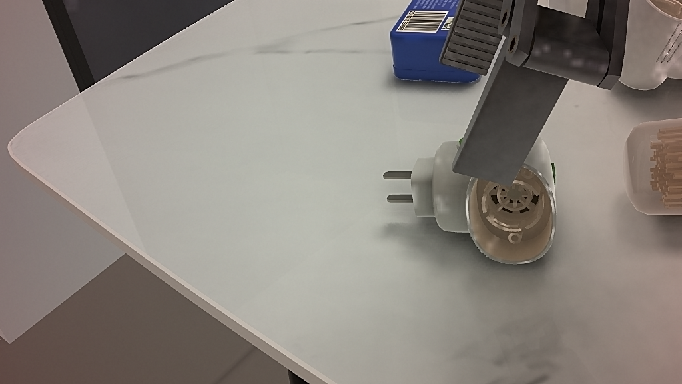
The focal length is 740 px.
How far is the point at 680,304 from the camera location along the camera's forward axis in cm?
29.8

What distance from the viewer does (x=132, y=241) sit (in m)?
0.386

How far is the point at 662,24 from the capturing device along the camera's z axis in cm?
38.3

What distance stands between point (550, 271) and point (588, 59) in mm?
128

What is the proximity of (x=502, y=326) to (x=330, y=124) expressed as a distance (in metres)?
0.188

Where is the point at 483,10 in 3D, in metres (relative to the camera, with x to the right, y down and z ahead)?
(0.064, -0.081, 0.333)

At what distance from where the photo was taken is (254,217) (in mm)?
386

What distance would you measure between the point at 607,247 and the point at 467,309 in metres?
0.071

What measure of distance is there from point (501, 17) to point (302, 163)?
195 mm

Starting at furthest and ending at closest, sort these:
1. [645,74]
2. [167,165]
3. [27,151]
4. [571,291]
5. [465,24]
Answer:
[27,151]
[167,165]
[645,74]
[465,24]
[571,291]

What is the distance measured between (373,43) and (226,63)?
10.7 centimetres

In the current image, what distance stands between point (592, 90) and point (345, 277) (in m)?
0.199

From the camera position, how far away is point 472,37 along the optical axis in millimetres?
342

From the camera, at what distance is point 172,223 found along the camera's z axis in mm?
393

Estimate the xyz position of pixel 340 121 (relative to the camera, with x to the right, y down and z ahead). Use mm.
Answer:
(-1, -42, 449)

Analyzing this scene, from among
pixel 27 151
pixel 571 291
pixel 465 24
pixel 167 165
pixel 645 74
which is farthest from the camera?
pixel 27 151

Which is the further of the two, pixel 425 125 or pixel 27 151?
pixel 27 151

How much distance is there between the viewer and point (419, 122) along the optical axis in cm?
43.5

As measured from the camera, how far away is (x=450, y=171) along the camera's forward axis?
32.6 cm

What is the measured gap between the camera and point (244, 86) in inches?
19.84

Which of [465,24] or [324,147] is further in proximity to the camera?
[324,147]

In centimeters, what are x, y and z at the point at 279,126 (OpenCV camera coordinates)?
(-3.8, -4.0, 45.5)

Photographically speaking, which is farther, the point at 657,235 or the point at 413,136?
the point at 413,136
